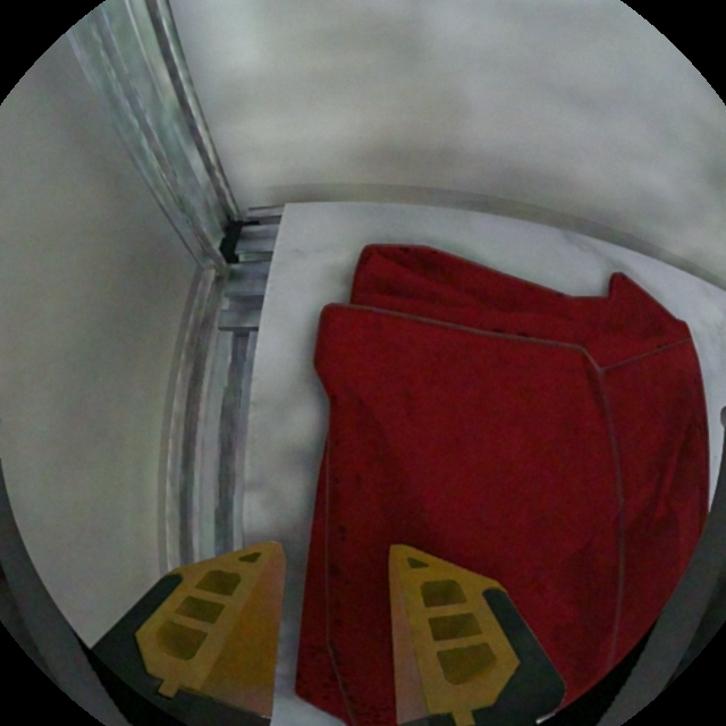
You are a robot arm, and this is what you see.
- d(the surface at <267, 140>, the surface at <241, 494>): 17.7cm
- d(the surface at <227, 271>, the surface at <500, 202>): 18.6cm
- d(the surface at <334, 126>, the surface at <211, 383>): 14.3cm
- distant one of the surface at <500, 202>, the surface at <211, 383>: the surface at <500, 202>
